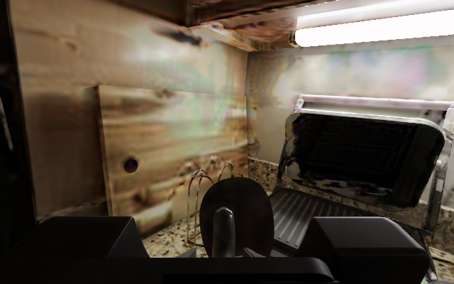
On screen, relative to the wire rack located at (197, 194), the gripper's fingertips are lower.
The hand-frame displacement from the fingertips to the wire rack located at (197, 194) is 0.05 meters left, 0.14 meters down and 0.25 meters forward.
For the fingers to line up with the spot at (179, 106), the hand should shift 0.10 meters left.
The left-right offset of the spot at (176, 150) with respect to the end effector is 0.11 meters left.
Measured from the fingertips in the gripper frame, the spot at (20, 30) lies 0.28 meters left, 0.16 meters up and 0.24 meters forward.
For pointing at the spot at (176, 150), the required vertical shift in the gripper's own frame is down.
